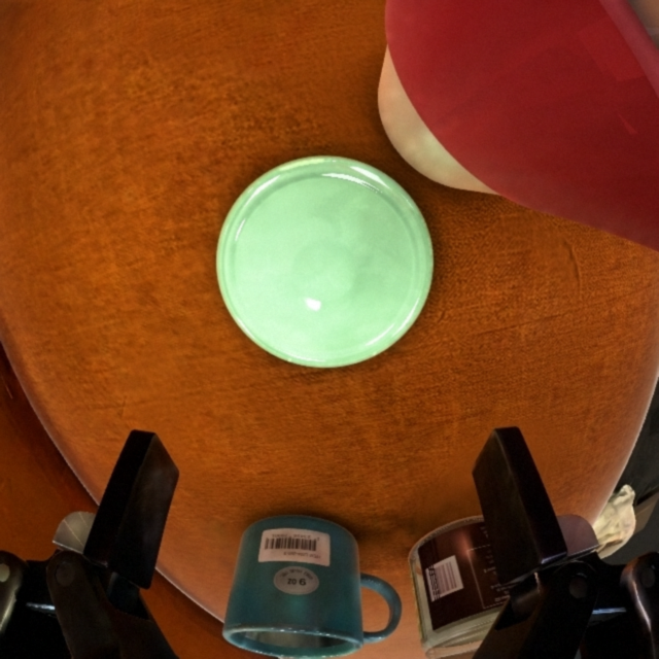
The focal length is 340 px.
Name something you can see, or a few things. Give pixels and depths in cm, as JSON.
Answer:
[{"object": "green jar lid", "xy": [332, 273], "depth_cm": 12.7}, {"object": "blue mug", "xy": [276, 586], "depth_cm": 14.5}]

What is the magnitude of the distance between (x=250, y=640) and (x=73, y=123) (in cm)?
31.1

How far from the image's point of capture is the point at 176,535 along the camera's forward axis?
0.224 metres

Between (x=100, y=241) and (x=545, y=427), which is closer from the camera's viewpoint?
(x=100, y=241)

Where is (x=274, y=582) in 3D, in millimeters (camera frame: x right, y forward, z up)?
(-30, 148, -137)

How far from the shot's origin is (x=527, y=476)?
0.208 feet

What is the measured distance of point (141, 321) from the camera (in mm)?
145

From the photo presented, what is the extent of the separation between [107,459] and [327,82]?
256 mm

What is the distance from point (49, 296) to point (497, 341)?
23.5cm

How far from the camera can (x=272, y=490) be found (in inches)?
7.43

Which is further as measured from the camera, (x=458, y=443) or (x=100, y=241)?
(x=458, y=443)

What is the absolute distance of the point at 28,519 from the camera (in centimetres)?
15.2

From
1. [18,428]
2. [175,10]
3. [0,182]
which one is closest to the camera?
[175,10]

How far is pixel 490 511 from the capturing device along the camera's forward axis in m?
0.072

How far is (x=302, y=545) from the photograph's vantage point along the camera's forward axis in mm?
171

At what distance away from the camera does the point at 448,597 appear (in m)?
0.153

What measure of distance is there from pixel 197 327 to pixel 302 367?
0.168 feet

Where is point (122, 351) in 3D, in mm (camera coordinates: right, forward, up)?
(-106, 152, -11)
